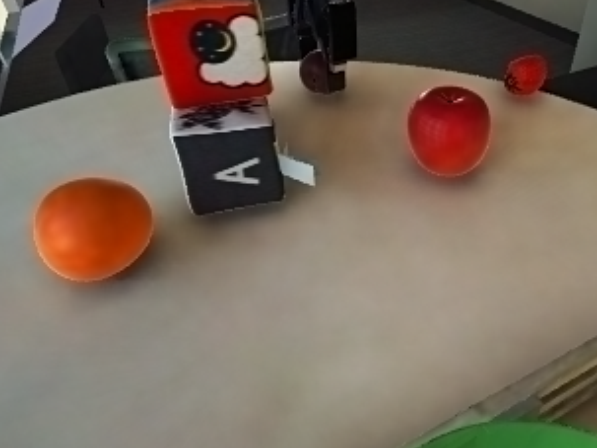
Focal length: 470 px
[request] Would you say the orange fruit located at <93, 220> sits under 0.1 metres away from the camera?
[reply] No.
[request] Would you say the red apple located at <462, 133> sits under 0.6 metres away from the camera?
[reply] Yes.
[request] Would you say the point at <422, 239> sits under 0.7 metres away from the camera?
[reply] Yes.
